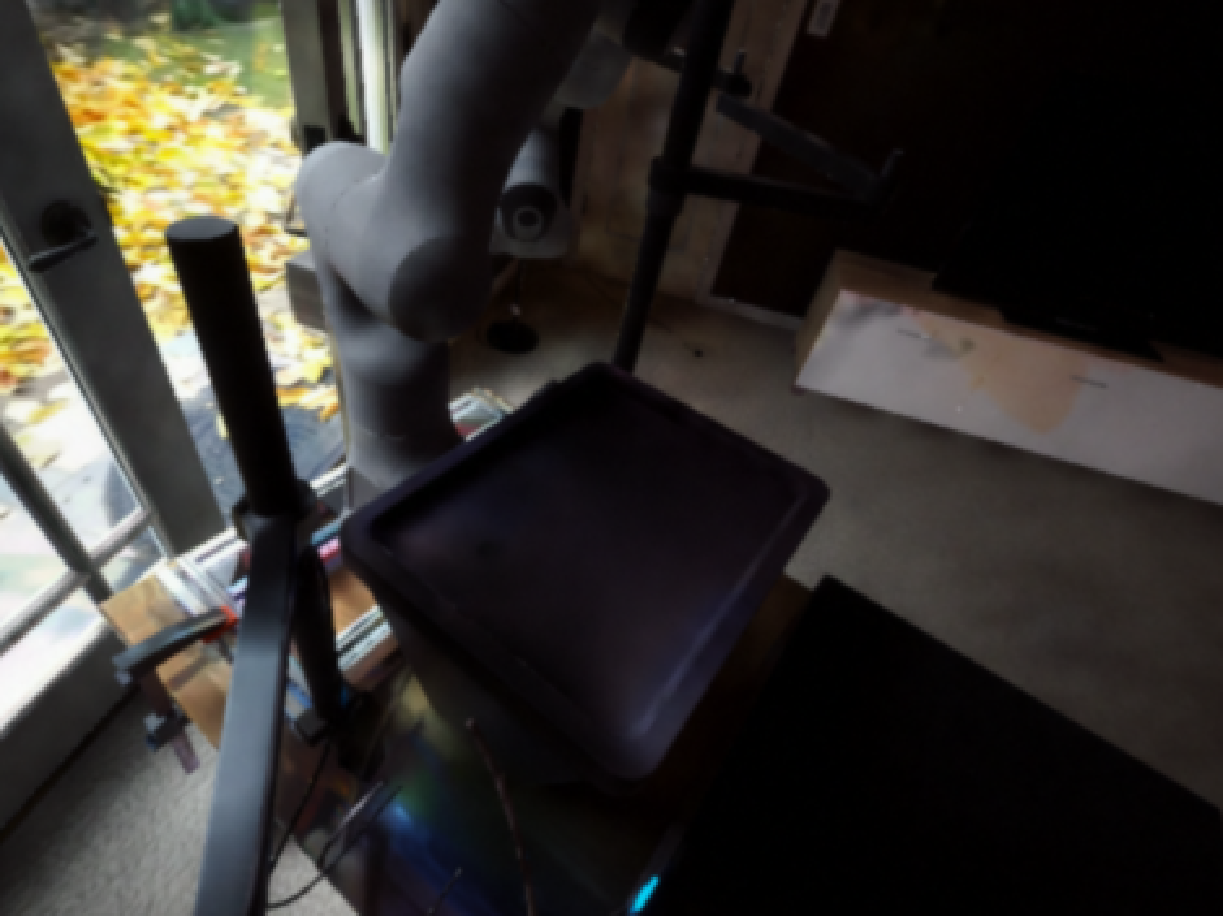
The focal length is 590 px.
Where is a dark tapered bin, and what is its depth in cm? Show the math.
Position in the image: (584, 534)
Endpoints: (437, 460), (733, 648)
Apparent size = √((733 - 437)² + (648 - 460)²) = 351 px
Physical size ≈ 27.9 cm
Distance from the camera = focal length · physical size / apparent size = 590 · 27.9 / 351 = 46.9 cm
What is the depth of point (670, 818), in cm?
57.1
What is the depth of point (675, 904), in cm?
41.4
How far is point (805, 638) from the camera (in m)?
0.552
